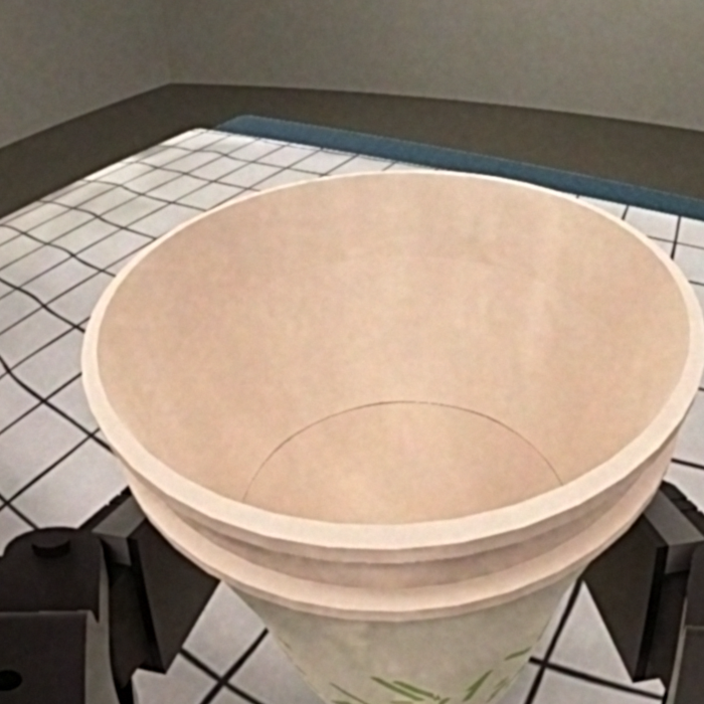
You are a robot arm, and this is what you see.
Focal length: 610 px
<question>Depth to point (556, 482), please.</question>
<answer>10.2 cm</answer>
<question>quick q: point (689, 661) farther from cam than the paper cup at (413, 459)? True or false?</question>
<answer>false</answer>
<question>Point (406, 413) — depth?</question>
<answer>12.2 cm</answer>
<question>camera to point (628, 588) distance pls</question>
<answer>7.3 cm</answer>
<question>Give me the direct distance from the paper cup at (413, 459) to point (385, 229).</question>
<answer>5.1 cm</answer>
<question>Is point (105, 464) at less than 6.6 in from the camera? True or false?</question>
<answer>false</answer>
